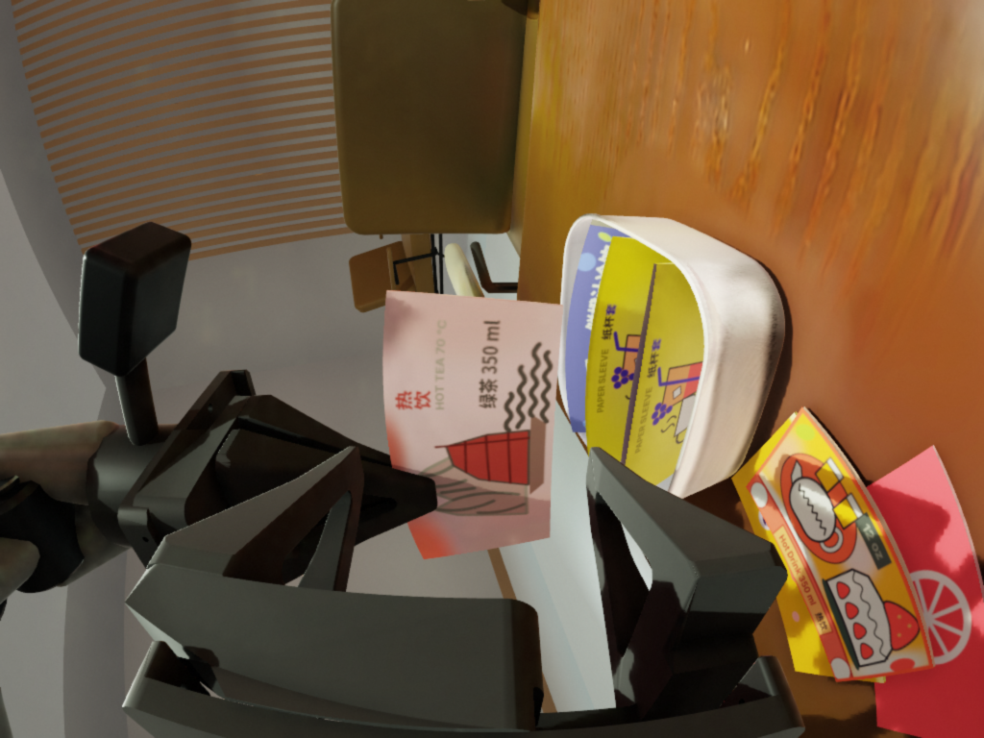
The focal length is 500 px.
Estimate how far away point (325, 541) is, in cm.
13.0
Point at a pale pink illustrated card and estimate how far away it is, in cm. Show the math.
Pixel: (465, 400)
Endpoints: (385, 423), (553, 433)
Apparent size = √((553 - 385)² + (433 - 423)²) = 168 px
Physical size ≈ 5.9 cm
Depth = focal length · physical size / apparent size = 500 · 5.9 / 168 = 17.6 cm
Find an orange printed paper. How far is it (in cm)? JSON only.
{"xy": [877, 583], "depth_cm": 13.3}
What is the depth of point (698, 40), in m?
0.187
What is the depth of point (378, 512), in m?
0.182
